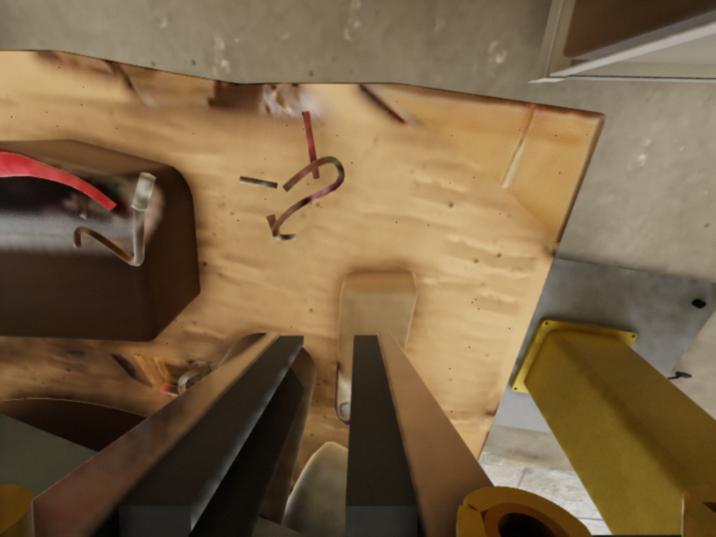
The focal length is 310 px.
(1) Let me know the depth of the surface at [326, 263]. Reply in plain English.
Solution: Looks like 15.2 cm.
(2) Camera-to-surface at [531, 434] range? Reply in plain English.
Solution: It's roughly 80.4 cm from the lens.
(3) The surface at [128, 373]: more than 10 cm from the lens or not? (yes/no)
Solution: yes
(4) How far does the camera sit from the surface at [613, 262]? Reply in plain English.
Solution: It's about 60.1 cm away.
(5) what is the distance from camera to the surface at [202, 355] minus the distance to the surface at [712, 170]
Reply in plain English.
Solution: -34.5 cm, approximately.
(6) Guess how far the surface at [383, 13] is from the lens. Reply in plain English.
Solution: I'd say 46.2 cm.
